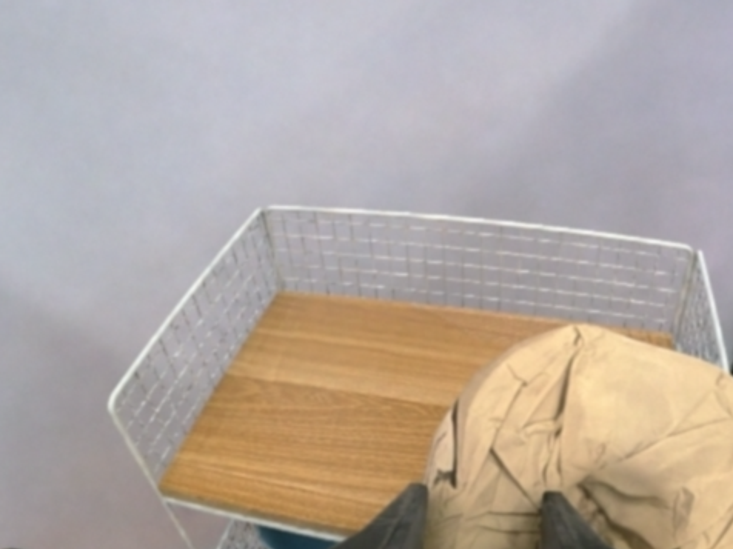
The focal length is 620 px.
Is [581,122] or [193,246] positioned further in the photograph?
[581,122]

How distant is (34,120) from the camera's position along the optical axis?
41.4 centimetres

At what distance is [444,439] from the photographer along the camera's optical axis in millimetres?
144

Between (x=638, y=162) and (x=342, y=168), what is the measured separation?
32.8 centimetres

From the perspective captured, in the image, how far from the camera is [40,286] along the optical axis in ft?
1.574

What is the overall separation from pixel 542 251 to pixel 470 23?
26.8 cm

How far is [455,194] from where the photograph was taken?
57.4 centimetres

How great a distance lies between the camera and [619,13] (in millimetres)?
516

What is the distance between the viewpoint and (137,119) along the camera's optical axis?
17.47 inches

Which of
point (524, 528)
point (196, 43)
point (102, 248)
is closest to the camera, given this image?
point (524, 528)

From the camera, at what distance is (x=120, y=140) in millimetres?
447

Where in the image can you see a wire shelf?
(287, 457)

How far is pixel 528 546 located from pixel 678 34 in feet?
1.938

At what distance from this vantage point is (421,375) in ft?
1.226

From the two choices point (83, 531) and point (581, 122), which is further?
point (83, 531)

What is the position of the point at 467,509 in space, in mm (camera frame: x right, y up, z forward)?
(23, -55, 135)

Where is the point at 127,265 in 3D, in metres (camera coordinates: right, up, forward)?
(-0.203, 0.014, 0.501)

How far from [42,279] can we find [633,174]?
0.592m
